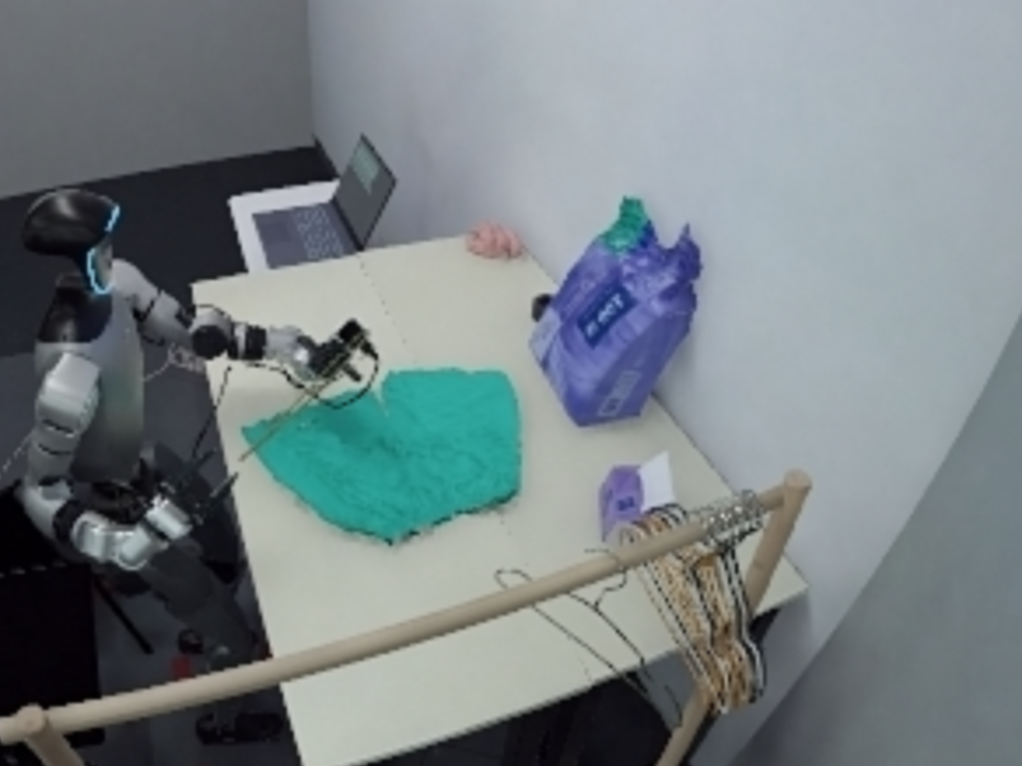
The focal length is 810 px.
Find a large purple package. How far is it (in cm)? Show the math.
Pixel: (614, 302)
Edge pixels: (563, 408), (663, 244)
Apparent span = √((663 − 563)² + (408 − 244)²) = 192 px
Real span ≈ 33.8 cm
Distance = focal length × real span / apparent span = 810 × 33.8 / 192 = 142.6 cm
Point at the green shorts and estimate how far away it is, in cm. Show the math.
Pixel: (404, 466)
Edge pixels: (290, 492), (521, 412)
Apparent span = √((521 − 290)² + (492 − 412)²) = 244 px
Real span ≈ 42.5 cm
Distance = focal length × real span / apparent span = 810 × 42.5 / 244 = 141.1 cm
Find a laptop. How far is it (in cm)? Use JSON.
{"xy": [372, 187], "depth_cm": 224.8}
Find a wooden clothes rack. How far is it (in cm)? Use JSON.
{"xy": [54, 746], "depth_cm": 60.2}
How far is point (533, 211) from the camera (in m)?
1.867
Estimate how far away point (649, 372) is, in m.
1.372
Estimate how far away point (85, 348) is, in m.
1.071
